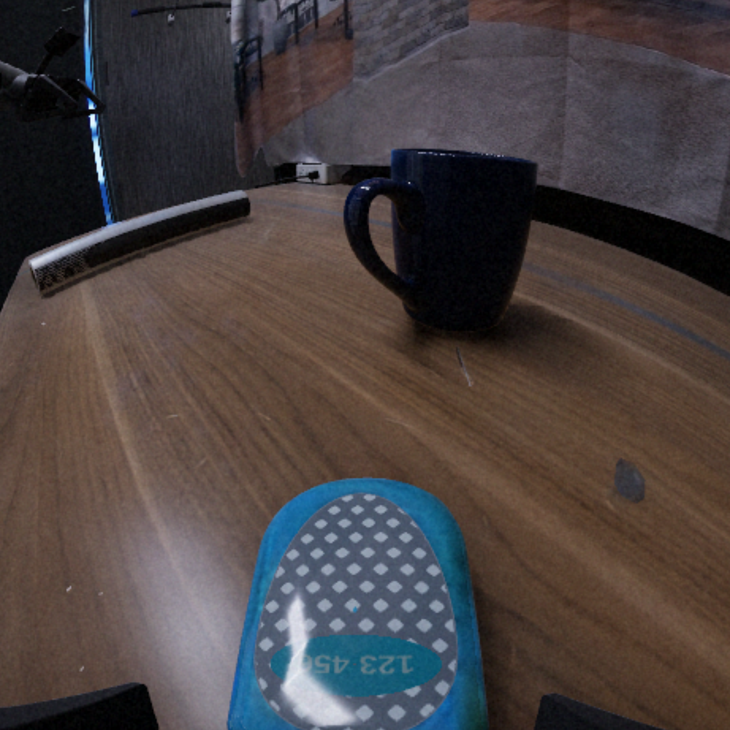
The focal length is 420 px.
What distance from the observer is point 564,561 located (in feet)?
0.38

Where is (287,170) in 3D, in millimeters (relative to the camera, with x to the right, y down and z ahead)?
(-217, -560, 1112)

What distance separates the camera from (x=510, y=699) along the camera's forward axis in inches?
3.10

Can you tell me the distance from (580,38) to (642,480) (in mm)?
572

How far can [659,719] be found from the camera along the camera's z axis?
0.211ft

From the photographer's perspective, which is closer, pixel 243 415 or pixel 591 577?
pixel 591 577

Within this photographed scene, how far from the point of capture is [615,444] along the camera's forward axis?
164mm

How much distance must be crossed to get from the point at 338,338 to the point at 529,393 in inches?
4.41

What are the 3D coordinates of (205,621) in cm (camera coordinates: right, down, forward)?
(-4.7, 7.2, 10.0)

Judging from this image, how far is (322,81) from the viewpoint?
2.664 ft

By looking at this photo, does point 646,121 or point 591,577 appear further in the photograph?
point 646,121

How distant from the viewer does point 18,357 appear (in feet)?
0.85

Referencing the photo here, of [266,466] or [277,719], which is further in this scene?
[266,466]

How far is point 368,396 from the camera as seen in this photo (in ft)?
0.64

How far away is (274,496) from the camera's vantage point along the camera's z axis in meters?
0.14

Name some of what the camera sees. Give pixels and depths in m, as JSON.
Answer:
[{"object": "turquoise case", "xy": [363, 722], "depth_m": 0.054}, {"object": "dark blue cup", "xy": [453, 200], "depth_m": 0.200}, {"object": "long white roll", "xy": [84, 262], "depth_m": 0.414}]

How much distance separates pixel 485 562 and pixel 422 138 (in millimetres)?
722

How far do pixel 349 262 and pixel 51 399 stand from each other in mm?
266
